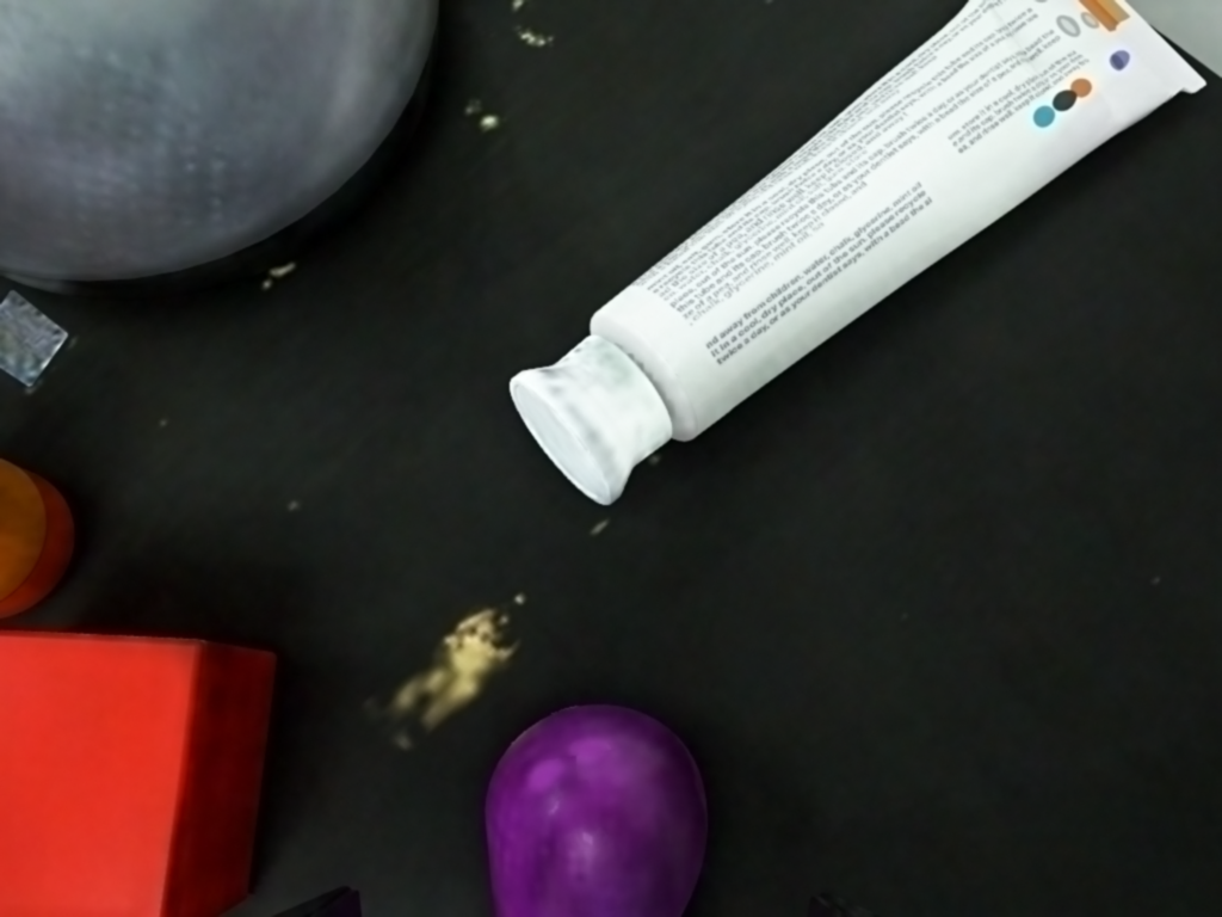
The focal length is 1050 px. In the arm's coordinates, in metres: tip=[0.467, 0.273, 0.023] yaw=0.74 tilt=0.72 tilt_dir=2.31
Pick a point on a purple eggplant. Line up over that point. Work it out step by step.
Purple eggplant: at (635, 786)
Where the gripper would land: (585, 888)
Gap right in the picture ≈ 0.008 m
Gap up in the picture ≈ 0.017 m
Picture right, in the arm's axes = (cos(yaw), sin(yaw)) = (cos(0.74), sin(0.74)) = (0.738, 0.674)
Picture up, in the arm's axes = (-sin(yaw), cos(yaw)) = (-0.674, 0.738)
Move = gap right × picture right + gap up × picture up = 0.008 × (0.738, 0.674) + 0.017 × (-0.674, 0.738) = (-0.006, 0.018) m
New position = tip + move = (0.467, 0.273) + (-0.006, 0.018) = (0.461, 0.291) m
Distance to move = √((-0.006)² + 0.018²) = 0.019 m
Already lined up (within 0.02 m)? 0.019 < 0.02, so yes
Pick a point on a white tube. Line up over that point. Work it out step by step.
White tube: at (813, 253)
Where the gripper would land: (585, 888)
Gap right in the picture ≈ 0.043 m
Gap up in the picture ≈ 0.120 m
Picture right, in the arm's axes = (cos(yaw), sin(yaw)) = (cos(0.74), sin(0.74)) = (0.738, 0.674)
Picture up, in the arm's axes = (-sin(yaw), cos(yaw)) = (-0.674, 0.738)
Move = gap right × picture right + gap up × picture up = 0.043 × (0.738, 0.674) + 0.120 × (-0.674, 0.738) = (-0.049, 0.118) m
New position = tip + move = (0.467, 0.273) + (-0.049, 0.118) = (0.418, 0.391) m
Distance to move = √((-0.049)² + 0.118²) = 0.128 m
Already lined up (within 0.02 m)? 0.128 ≥ 0.02, so no
